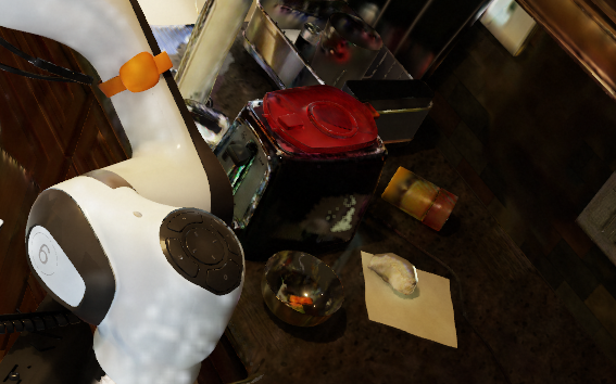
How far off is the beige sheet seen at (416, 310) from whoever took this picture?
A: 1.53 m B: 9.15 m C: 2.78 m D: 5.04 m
A
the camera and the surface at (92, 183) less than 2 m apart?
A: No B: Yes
B
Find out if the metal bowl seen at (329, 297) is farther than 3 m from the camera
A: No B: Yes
A
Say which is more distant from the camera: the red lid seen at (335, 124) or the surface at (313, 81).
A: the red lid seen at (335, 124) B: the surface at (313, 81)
B
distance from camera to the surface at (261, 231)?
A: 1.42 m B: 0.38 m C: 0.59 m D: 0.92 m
A
